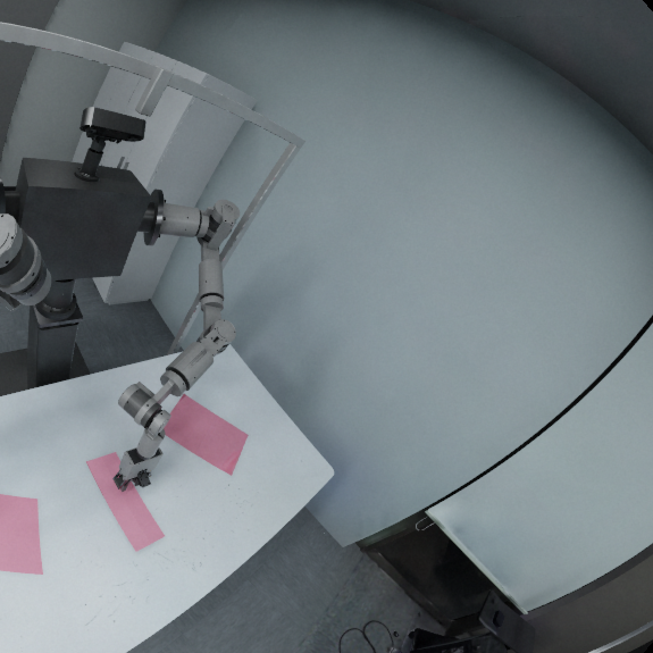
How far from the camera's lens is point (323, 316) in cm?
177.3

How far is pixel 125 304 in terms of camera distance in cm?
226.9

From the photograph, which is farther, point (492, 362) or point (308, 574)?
point (308, 574)

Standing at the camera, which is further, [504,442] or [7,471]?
[504,442]

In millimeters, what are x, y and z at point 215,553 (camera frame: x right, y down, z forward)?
(-312, 678, 779)

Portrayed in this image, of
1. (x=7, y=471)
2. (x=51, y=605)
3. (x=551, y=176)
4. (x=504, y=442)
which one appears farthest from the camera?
(x=504, y=442)

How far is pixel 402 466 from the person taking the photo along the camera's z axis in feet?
5.480

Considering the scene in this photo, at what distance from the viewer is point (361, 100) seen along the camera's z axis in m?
1.473

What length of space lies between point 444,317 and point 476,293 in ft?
0.617

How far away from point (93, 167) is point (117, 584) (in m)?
1.027

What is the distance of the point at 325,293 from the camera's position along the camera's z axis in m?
1.748

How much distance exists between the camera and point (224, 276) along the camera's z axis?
6.773 ft

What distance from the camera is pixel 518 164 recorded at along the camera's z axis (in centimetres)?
120.3

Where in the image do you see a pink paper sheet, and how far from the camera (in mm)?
(189,418), 1086 mm

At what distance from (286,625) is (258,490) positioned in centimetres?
109.2

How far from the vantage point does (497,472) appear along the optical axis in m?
1.421

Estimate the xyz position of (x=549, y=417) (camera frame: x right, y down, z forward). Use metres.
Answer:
(1.067, 0.422, 1.289)

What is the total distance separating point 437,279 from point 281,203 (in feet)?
3.173
